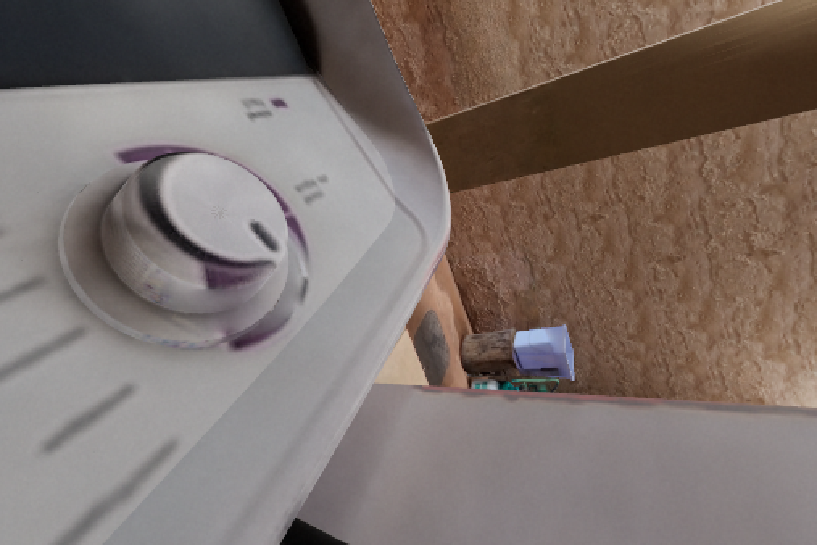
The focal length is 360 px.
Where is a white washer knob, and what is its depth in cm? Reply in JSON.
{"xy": [132, 247], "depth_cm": 8.5}
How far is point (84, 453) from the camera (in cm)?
7.4
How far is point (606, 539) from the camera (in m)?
0.13
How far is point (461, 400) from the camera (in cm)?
20.9
